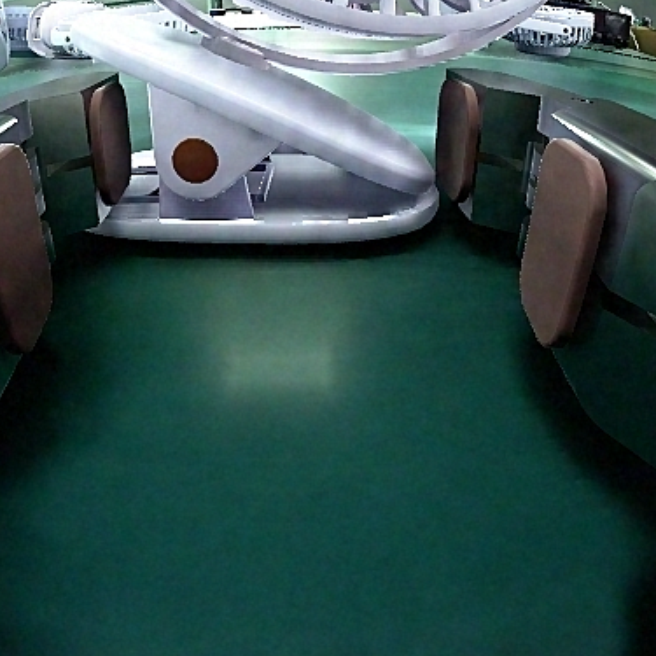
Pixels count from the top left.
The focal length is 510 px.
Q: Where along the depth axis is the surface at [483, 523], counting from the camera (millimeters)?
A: ~67 mm
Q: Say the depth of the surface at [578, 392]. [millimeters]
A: ~67 mm
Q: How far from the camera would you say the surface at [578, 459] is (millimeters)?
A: ~76 mm
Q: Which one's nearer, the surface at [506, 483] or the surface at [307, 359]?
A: the surface at [506, 483]
